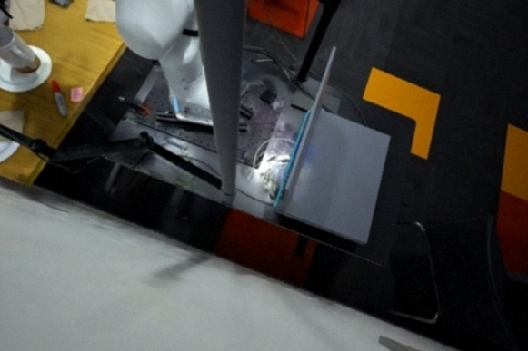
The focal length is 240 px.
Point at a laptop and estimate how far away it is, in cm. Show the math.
Location: (336, 145)
Edge pixels: (302, 129), (385, 158)
Span in pixels = sqrt((385 - 302)**2 + (158 - 129)**2) = 88 px
Actual span ~ 29.1 cm
Distance = focal length * actual span / span in pixels = 240 * 29.1 / 88 = 79.4 cm
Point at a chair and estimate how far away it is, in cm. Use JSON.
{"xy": [482, 268], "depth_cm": 85.9}
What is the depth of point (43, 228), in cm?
46.6
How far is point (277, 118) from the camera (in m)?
0.88
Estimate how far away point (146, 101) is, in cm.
84.1
